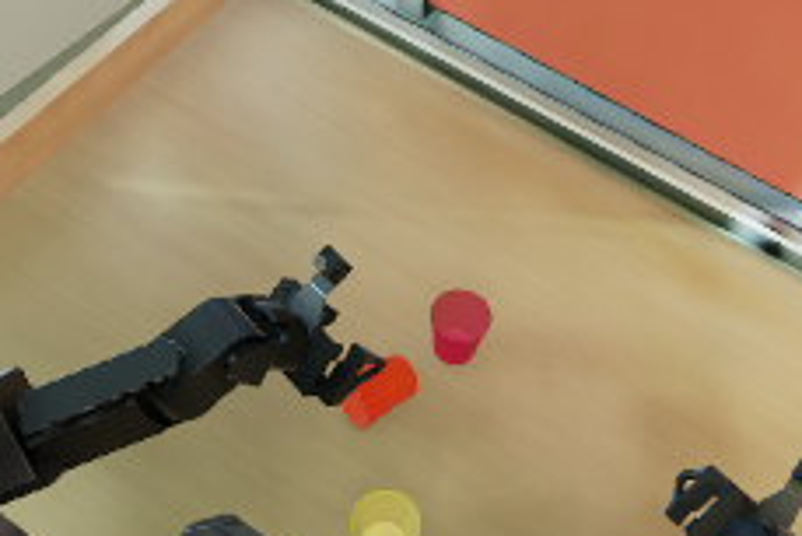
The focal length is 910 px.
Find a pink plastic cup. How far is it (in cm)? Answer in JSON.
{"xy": [457, 334], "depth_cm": 119.7}
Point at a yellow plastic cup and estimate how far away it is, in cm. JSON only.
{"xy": [393, 530], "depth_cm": 106.9}
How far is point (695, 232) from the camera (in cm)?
131.5
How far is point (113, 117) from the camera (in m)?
1.298
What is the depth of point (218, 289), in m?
1.190
